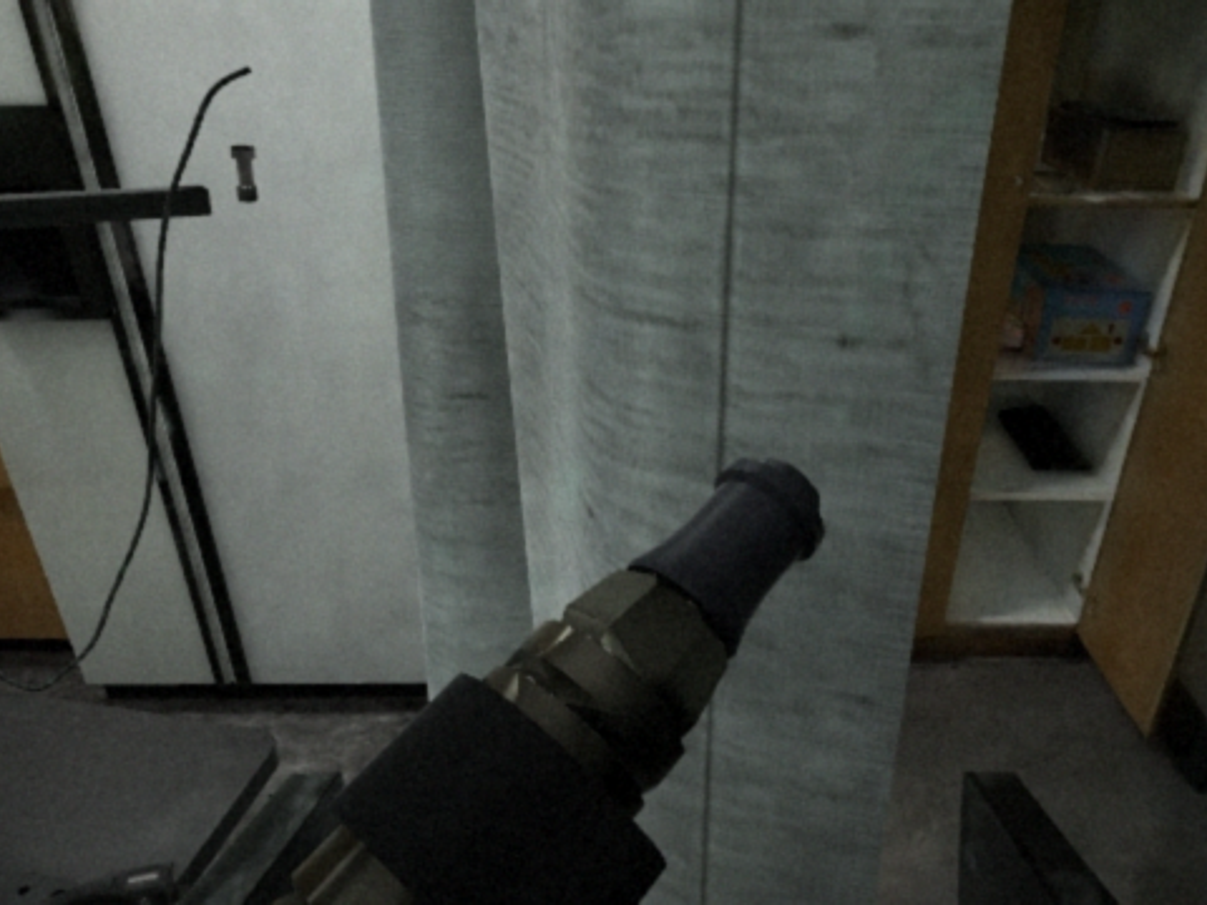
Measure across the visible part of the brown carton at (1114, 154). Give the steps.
Real span ≈ 11.3 cm
Endpoints: (1108, 190), (1119, 126)
Apparent span = √((1119 − 1108)² + (190 − 126)²) = 65 px
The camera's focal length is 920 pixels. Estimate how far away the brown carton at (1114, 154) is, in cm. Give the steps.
Distance from the camera = focal length × real span ÷ apparent span = 920 × 11.3 ÷ 65 = 159.9 cm
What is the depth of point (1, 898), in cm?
59.1
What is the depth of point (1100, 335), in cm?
185.7
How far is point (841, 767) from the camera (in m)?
0.179
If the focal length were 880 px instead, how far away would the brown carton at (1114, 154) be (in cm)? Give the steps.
Distance from the camera = focal length × real span ÷ apparent span = 880 × 11.3 ÷ 65 = 153.0 cm
